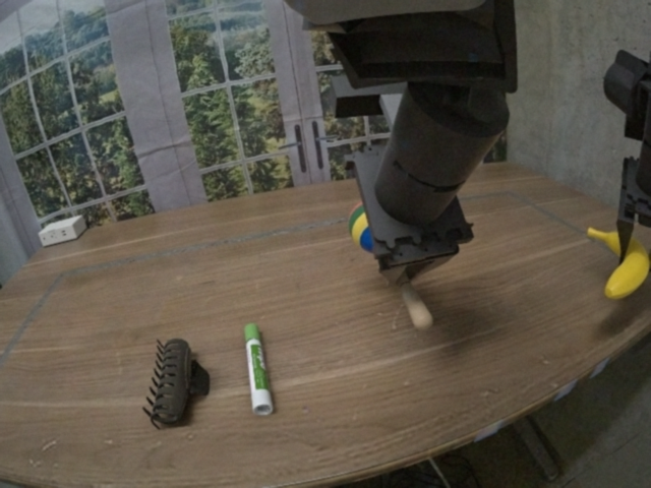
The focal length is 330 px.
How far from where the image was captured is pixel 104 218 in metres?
0.77

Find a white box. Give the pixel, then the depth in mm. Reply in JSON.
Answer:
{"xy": [57, 234], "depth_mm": 688}

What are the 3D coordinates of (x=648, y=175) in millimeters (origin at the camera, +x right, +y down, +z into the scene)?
(330, -70, 218)

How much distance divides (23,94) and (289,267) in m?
0.85

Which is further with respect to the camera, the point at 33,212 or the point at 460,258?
the point at 33,212

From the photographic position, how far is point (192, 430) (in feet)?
0.84

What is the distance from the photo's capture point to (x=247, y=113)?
752mm

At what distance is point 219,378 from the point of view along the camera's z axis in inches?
12.33

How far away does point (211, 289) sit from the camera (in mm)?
465

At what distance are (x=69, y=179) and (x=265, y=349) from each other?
771 mm

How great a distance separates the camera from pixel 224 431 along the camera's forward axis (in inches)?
10.05

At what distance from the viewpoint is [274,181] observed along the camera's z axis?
84.5 cm

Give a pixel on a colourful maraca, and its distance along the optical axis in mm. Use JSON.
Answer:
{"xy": [413, 302], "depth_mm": 269}

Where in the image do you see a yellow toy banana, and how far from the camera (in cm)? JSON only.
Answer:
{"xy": [638, 259], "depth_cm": 24.9}

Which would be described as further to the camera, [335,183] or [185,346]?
[335,183]

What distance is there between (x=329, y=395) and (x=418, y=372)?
0.09m

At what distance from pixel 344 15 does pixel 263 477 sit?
293mm

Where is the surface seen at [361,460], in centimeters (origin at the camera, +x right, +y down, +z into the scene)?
(2.9, 17.2, 22.5)

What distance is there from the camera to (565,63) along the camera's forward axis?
0.62m

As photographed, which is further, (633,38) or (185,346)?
(633,38)
